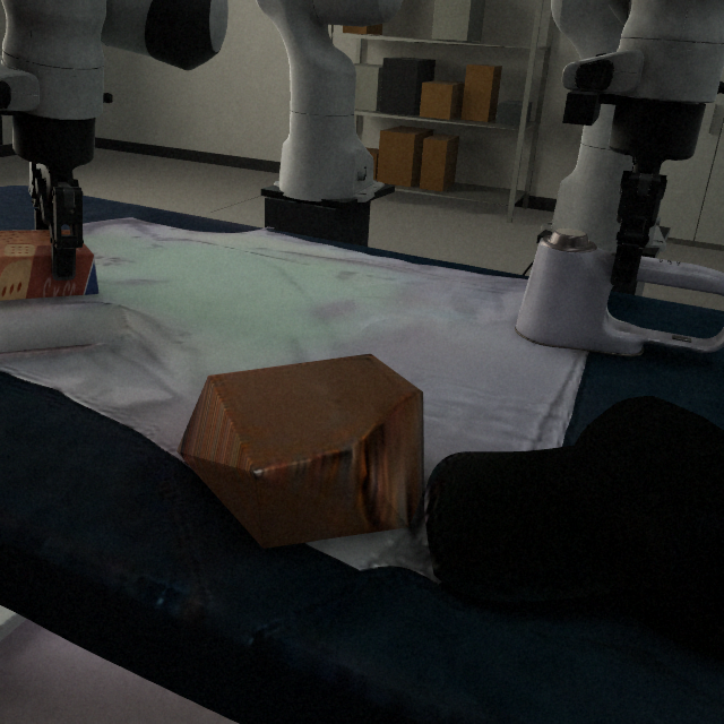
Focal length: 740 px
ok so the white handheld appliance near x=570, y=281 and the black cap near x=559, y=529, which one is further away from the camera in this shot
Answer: the white handheld appliance
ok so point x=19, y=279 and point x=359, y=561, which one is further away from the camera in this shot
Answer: point x=19, y=279
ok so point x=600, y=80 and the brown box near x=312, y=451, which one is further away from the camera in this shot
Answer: point x=600, y=80
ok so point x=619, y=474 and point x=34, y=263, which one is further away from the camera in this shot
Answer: point x=34, y=263
